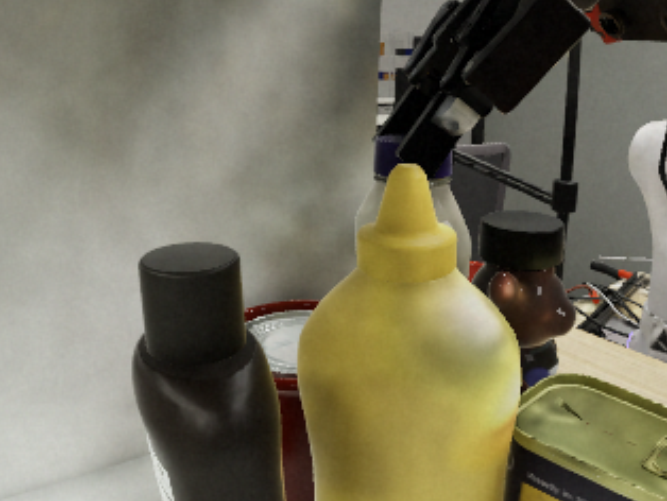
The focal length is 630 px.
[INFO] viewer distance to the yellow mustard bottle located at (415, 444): 20.3cm
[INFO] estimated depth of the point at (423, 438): 20.1cm
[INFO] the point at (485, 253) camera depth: 26.5cm
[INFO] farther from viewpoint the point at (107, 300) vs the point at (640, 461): the point at (107, 300)
